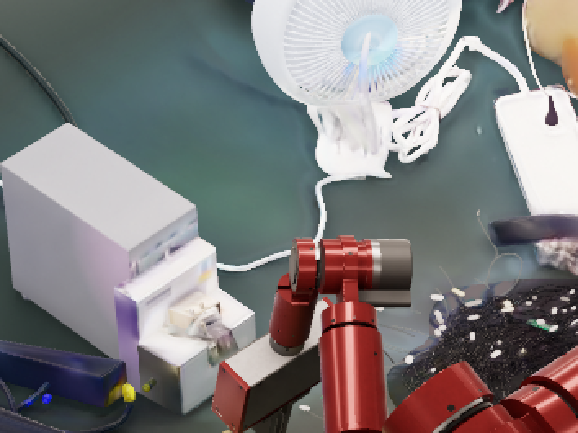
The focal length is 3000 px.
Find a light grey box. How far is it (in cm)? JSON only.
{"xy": [172, 316], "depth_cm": 340.9}
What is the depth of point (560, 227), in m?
3.597
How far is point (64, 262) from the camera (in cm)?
346.6
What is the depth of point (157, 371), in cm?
338.7
